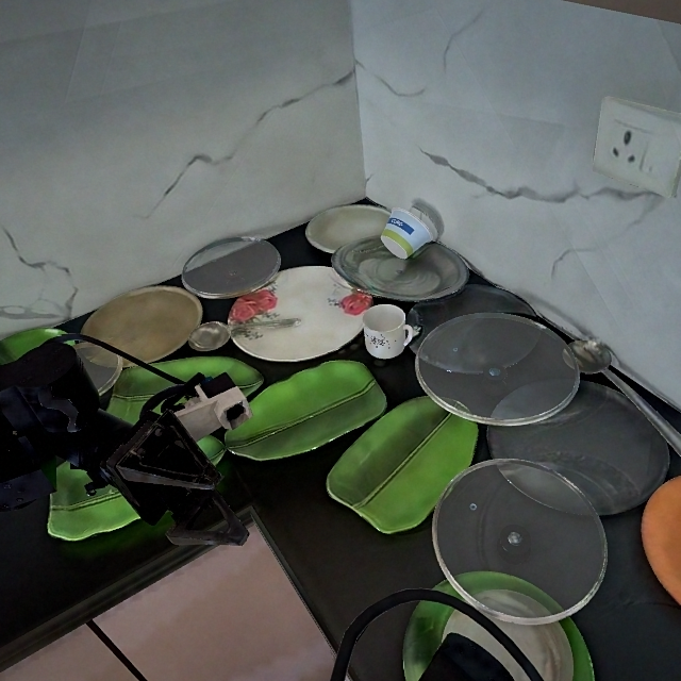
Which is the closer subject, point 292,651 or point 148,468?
point 148,468

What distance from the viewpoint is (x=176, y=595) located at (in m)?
0.857

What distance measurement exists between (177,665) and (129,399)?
16.90 inches

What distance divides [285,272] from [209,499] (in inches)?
25.81

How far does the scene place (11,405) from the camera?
513mm

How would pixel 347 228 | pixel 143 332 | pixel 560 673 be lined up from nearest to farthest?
1. pixel 560 673
2. pixel 143 332
3. pixel 347 228

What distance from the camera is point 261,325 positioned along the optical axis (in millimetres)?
1048

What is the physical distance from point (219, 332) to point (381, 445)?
0.382 metres

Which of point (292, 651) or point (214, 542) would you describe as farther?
point (292, 651)

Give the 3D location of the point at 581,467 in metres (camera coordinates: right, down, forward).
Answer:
(0.314, 0.166, 0.787)

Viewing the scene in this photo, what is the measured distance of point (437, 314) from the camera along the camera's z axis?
104.3 cm

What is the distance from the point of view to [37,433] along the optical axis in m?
0.562

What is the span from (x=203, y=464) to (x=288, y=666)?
2.871 feet

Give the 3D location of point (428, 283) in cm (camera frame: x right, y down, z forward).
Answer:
(16.1, -10.5, 110.8)

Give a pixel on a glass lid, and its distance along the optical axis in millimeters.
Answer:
[498,375], 880 millimeters

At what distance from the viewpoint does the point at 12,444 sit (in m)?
0.555

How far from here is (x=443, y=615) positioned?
664 mm

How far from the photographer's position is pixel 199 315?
1104 millimetres

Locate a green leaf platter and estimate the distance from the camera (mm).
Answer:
(275,430), 891 mm
